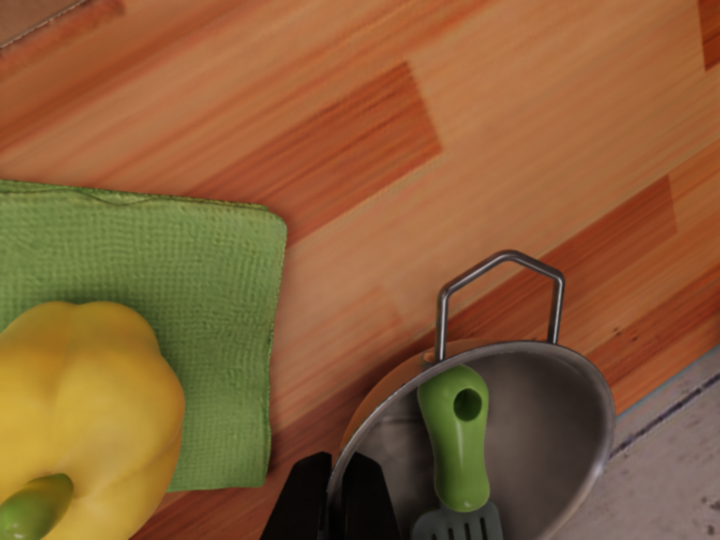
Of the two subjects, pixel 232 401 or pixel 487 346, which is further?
pixel 232 401

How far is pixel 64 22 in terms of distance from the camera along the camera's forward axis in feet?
0.35

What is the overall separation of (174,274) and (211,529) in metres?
0.11

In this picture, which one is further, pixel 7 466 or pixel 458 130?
pixel 458 130

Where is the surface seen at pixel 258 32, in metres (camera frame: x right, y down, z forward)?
(-0.028, -0.065, 0.119)

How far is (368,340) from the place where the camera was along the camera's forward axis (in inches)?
6.45

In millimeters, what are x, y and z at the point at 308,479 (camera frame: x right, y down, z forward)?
(-14, 58, 121)

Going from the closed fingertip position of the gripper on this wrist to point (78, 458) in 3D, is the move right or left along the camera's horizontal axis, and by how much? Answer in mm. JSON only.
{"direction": "left", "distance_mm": 45}

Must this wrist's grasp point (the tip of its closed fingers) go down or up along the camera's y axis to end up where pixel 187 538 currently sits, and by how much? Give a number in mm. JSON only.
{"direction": "down", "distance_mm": 39}

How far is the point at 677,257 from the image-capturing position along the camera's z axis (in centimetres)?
19.9

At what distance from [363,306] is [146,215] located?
0.08 metres

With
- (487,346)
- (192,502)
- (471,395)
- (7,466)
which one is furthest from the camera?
(192,502)

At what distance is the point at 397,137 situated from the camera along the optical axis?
14.1cm

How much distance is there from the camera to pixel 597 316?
196 millimetres

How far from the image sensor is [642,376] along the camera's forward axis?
22.1 centimetres

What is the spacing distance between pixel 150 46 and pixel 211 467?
0.14 m

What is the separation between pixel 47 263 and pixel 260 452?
0.09 m

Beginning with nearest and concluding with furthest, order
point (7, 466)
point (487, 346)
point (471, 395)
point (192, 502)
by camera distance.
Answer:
point (7, 466), point (487, 346), point (471, 395), point (192, 502)

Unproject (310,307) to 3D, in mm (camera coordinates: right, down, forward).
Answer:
(-17, 13, 152)

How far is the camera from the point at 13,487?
0.254 ft

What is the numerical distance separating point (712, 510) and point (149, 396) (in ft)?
0.71

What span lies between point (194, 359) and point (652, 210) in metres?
0.19

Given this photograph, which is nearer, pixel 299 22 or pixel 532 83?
pixel 299 22

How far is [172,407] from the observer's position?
0.09 metres

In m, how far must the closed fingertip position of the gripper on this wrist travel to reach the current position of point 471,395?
0.05

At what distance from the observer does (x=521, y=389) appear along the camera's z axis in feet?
0.53

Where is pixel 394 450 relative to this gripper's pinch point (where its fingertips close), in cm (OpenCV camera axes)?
(2.0, 0.1, 2.5)
